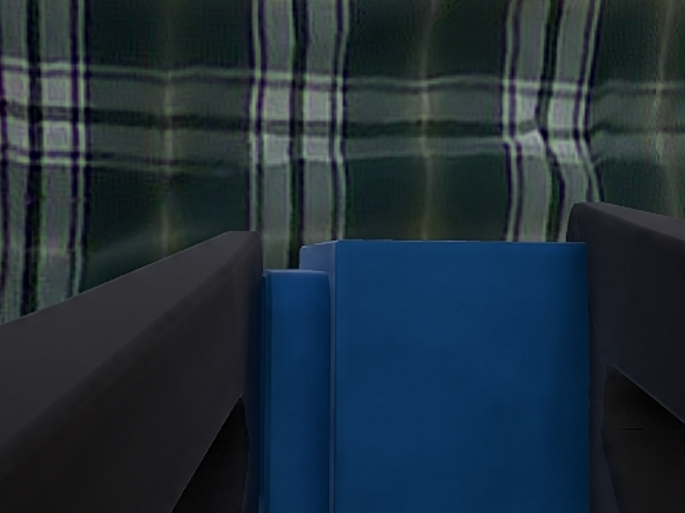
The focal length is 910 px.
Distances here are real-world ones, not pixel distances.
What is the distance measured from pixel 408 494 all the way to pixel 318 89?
0.083 metres

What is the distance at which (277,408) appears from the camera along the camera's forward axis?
65 mm

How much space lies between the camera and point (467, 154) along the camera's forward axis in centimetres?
13.9

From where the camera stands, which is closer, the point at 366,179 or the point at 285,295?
the point at 285,295

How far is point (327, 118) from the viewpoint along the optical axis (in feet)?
0.445

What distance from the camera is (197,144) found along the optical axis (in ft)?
0.443

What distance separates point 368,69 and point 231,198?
2.8 centimetres

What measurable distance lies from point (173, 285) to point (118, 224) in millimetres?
90

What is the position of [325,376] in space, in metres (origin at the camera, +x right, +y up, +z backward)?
(-0.001, -0.009, -0.066)

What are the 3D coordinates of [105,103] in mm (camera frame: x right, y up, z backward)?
(-35, 22, -133)

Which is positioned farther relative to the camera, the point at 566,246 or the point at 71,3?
the point at 71,3

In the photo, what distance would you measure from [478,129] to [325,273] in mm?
76

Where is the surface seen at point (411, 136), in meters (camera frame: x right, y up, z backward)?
(0.010, 0.018, -0.138)

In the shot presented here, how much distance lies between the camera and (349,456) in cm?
6.4

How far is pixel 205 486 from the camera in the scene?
6.3cm

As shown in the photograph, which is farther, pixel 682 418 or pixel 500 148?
pixel 500 148

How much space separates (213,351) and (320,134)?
0.287 ft

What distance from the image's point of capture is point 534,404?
0.214ft

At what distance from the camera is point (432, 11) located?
13.6 cm

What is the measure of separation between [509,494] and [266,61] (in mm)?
86

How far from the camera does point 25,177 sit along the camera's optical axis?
0.134 m
